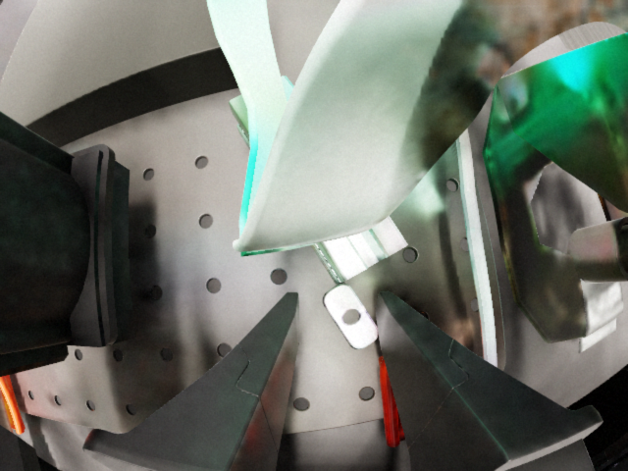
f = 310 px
Question: Compute the depth of the flat metal plate located at column 354, row 333 in camera coordinates. No need to be exact. Say it as you would aloud.
Answer: Ten centimetres

Question: Compute the depth of the spot at pixel column 307, row 449 in camera coordinates. No need to be exact. Say it as you would aloud.
Answer: Eleven centimetres

Question: Compute the depth of the spot at pixel column 338, row 468 in camera coordinates. No need to be exact. Say it as you would aloud.
Answer: Eleven centimetres

Question: Compute the depth of the spot at pixel column 76, row 305 in camera coordinates. No need to be exact. Say it as you would aloud.
Answer: Seven centimetres

Question: Compute the depth of the spot at pixel column 489, row 359 in camera coordinates. No need to be exact. Say it as you would aloud.
Answer: Nine centimetres

